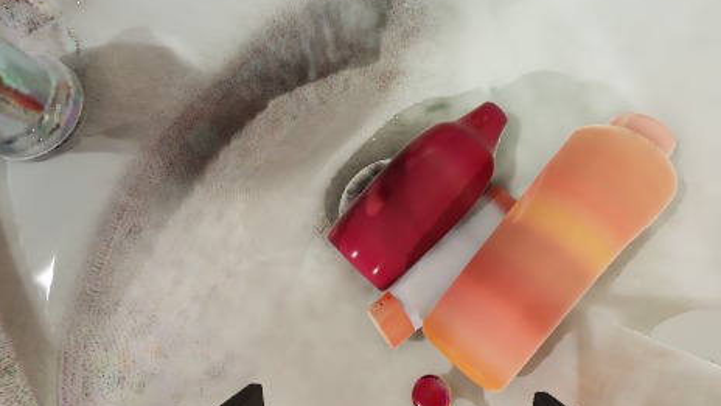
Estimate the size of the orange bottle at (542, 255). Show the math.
True size: about 21.2 cm
Endpoints: (449, 360), (661, 123)
Size in pixels = sqrt((661 - 449)^2 + (360 - 123)^2) = 318 px
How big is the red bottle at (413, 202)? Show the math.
True size: about 17.7 cm
Endpoints: (352, 264), (503, 112)
Size in pixels = sqrt((503 - 352)^2 + (264 - 112)^2) = 214 px
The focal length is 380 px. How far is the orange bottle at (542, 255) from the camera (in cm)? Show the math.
Depth = focal length * true size / size in pixels = 380 * 21.2 / 318 = 25.3 cm
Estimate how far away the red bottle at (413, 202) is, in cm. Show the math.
Depth = focal length * true size / size in pixels = 380 * 17.7 / 214 = 31.4 cm
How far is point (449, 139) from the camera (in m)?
0.30
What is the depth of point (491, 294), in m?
0.24
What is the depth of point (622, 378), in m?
0.24
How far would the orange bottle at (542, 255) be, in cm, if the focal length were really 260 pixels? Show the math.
Depth = focal length * true size / size in pixels = 260 * 21.2 / 318 = 17.3 cm
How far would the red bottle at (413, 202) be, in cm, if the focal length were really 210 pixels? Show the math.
Depth = focal length * true size / size in pixels = 210 * 17.7 / 214 = 17.4 cm
